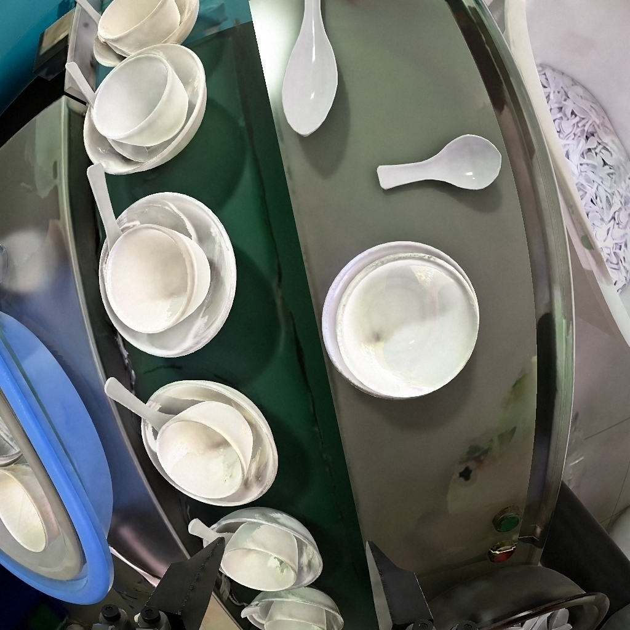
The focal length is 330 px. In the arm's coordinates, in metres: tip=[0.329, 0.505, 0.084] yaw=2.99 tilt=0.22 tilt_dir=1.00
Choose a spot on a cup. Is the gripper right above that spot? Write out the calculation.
Cup: pixel (218, 438)
Spot straight below the gripper: (318, 416)
Offset right in the image: about -0.086 m
Offset up in the image: about -0.021 m
Image right, in the arm's axes = (cos(yaw), sin(yaw)) = (cos(2.99), sin(2.99)) = (-0.989, 0.151)
Image up, in the arm's axes = (-sin(yaw), cos(yaw)) = (-0.151, -0.989)
Move = offset right * image right + offset up * image up = -0.086 * (-0.989, 0.151) + (-0.021) * (-0.151, -0.989) = (0.088, 0.008) m
New position = tip + move = (0.329, 0.505) + (0.088, 0.008) = (0.417, 0.513) m
Distance to move = sqrt(0.088^2 + 0.008^2) = 0.088 m
Lined up (within 0.02 m)? 0.088 >= 0.02, so no
